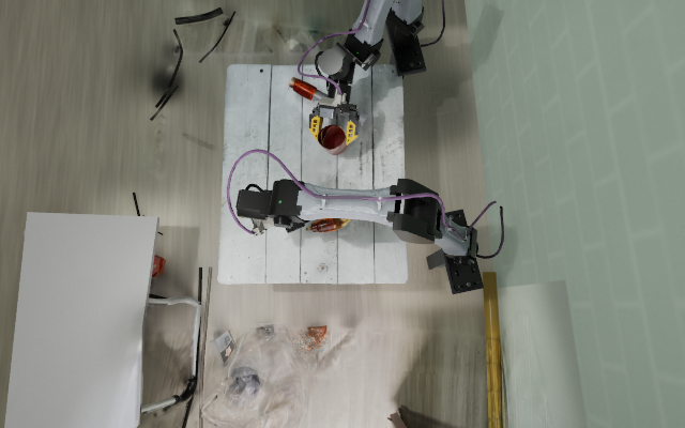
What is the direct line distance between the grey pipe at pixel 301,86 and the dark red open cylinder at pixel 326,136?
about 16.4 cm
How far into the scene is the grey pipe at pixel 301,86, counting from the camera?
about 121.1 cm
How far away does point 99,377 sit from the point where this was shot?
about 115.3 cm
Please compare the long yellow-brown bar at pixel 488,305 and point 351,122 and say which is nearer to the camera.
point 351,122
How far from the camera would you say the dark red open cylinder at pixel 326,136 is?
about 117.4 cm
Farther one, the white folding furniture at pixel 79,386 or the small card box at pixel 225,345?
the small card box
